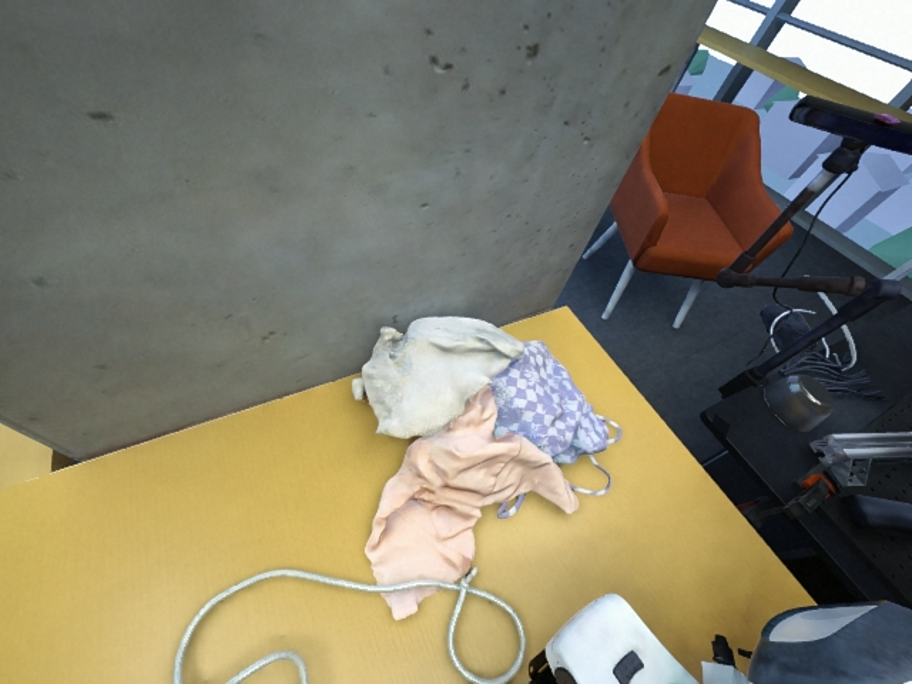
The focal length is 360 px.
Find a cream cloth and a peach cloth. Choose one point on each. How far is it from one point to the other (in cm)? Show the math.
Cream cloth: pixel (451, 348), depth ≈ 47.6 cm
Peach cloth: pixel (465, 449), depth ≈ 41.1 cm
Difference across the image ≈ 11.4 cm
Depth difference = 47.6 - 41.1 = 6.5 cm
Straight-line distance = √(difference across the image² + depth difference²) = √(11.4² + 6.5²) = 13.1 cm
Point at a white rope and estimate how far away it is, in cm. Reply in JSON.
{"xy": [274, 573], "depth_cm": 39.2}
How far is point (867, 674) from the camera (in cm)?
15.8
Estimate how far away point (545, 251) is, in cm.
54.8
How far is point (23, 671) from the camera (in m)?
0.33
